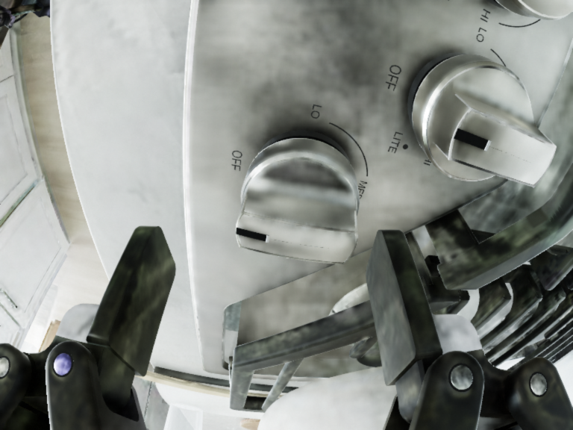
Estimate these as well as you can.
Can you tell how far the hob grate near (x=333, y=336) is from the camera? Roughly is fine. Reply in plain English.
14 cm, roughly.
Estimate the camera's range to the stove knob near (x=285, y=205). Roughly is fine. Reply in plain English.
About 9 cm from the camera.
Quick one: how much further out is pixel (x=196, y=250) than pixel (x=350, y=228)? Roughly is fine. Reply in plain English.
7 cm behind.
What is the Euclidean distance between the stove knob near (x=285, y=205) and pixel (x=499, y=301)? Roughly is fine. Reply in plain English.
approx 14 cm
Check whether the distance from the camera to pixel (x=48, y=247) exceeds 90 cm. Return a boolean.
True
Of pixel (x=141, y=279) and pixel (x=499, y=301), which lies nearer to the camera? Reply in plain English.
The closer one is pixel (x=141, y=279).
